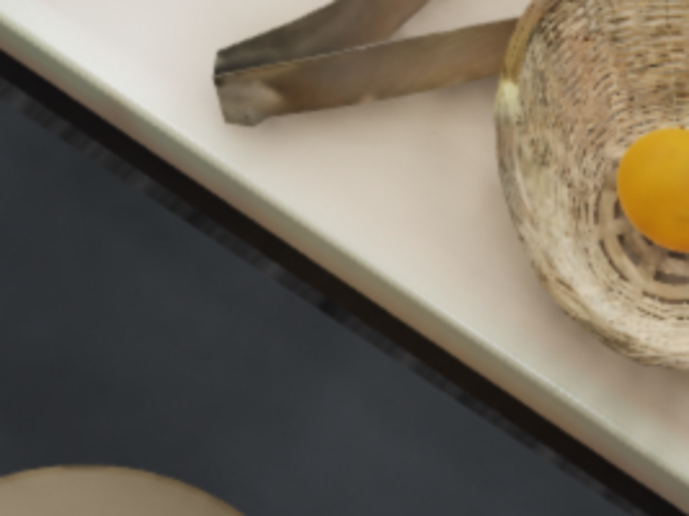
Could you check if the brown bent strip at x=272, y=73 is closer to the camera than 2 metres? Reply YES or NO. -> YES
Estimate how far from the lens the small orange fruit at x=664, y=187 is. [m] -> 1.26 metres
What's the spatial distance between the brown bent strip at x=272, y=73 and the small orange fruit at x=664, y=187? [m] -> 0.21 metres
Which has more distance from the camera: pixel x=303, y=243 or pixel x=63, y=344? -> Pixel x=63, y=344
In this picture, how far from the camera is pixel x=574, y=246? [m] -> 1.31 metres
